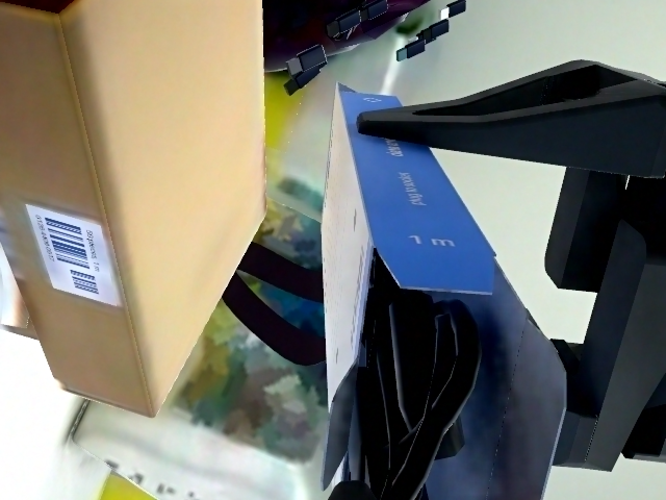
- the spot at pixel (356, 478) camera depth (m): 0.13
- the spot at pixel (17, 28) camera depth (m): 0.27
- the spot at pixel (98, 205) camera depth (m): 0.33
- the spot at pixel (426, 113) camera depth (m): 0.21
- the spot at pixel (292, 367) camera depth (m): 0.76
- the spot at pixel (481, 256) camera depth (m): 0.12
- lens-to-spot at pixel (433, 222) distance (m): 0.13
